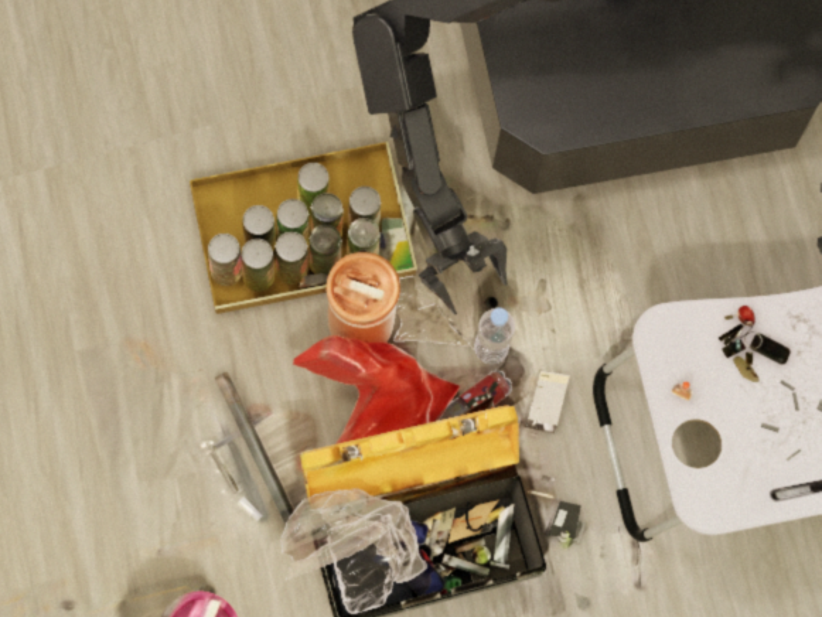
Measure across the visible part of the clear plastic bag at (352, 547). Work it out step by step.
Real span ≈ 21.6 cm
Opposite edges: (288, 570), (413, 527)
Apparent span = sqrt((413 - 288)^2 + (570 - 527)^2) = 132 px
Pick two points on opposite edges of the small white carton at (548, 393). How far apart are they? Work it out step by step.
Real span ≈ 10.7 cm
Opposite edges: (540, 429), (554, 372)
Apparent span = sqrt((554 - 540)^2 + (429 - 372)^2) = 59 px
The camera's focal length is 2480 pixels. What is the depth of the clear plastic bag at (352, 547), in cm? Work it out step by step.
Depth = focal length * real span / apparent span = 2480 * 21.6 / 132 = 405.8 cm
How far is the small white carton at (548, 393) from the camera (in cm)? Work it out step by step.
Depth = focal length * real span / apparent span = 2480 * 10.7 / 59 = 449.8 cm
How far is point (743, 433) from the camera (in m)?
4.082
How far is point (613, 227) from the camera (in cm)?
447.2
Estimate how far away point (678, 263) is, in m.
4.449
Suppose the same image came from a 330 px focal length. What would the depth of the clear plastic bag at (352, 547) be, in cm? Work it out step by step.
Depth = focal length * real span / apparent span = 330 * 21.6 / 132 = 54.0 cm
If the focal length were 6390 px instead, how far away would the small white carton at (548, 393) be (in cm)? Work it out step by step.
Depth = focal length * real span / apparent span = 6390 * 10.7 / 59 = 1158.9 cm
